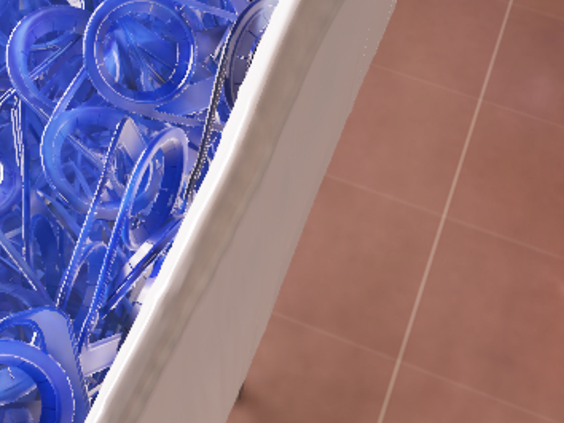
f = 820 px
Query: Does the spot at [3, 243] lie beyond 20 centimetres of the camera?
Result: Yep.
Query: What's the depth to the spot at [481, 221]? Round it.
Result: 152 centimetres.
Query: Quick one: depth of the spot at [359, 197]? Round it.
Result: 153 centimetres.
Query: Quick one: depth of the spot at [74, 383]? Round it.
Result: 34 centimetres.
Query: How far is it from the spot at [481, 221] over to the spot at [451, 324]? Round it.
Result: 22 centimetres.
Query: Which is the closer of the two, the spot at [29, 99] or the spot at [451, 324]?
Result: The spot at [29, 99].
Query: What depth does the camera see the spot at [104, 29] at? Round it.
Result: 42 centimetres.
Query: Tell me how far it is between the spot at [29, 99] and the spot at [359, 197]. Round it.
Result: 115 centimetres.
